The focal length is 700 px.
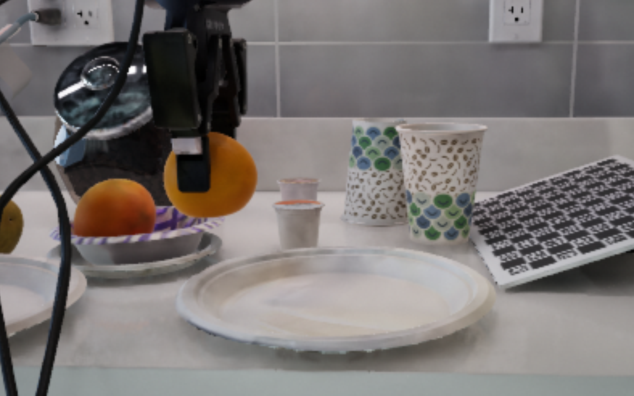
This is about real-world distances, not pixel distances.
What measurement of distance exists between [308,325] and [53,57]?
2.292 feet

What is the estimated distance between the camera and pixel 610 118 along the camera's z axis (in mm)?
922

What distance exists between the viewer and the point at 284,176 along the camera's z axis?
978 mm

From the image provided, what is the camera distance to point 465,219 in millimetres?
674

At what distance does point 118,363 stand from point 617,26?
30.95 inches

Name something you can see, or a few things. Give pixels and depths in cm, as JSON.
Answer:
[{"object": "paper cup", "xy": [443, 213], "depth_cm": 66.4}, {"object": "checkered calibration board", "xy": [580, 218], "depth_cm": 62.6}, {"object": "small cup", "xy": [303, 224], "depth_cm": 64.5}, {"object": "orange", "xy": [221, 200], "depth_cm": 47.5}, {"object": "white plate", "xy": [354, 317], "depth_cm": 48.1}]

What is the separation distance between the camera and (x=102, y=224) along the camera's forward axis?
2.012 ft

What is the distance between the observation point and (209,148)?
47.9 cm

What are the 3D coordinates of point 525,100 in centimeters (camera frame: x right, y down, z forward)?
(28.3, -13.2, 94.6)

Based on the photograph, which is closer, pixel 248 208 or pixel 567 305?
pixel 567 305

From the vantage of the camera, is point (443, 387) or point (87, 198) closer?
point (443, 387)

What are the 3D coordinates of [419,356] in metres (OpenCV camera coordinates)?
(0.062, 0.096, 0.419)

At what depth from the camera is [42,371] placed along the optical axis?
0.288 m

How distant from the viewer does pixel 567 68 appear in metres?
0.933

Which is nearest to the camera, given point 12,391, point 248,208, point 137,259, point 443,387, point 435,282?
point 12,391

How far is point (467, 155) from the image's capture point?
0.652 meters

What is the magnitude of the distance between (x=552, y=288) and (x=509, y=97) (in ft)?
1.523

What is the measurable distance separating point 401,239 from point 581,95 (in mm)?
401
